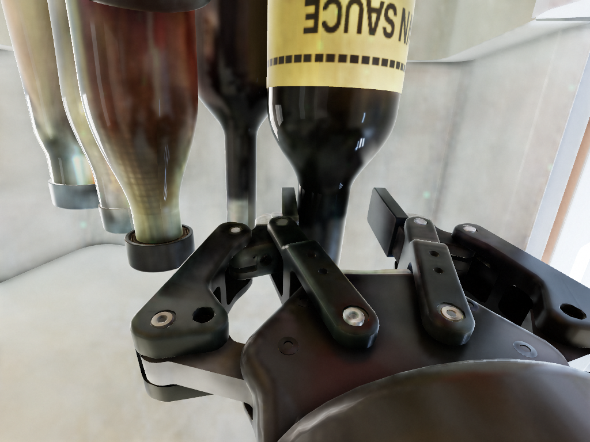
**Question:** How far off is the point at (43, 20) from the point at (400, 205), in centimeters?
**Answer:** About 26.4 cm

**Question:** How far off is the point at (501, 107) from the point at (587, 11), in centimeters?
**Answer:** About 5.8 cm

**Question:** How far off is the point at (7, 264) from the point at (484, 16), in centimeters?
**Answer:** About 37.0 cm

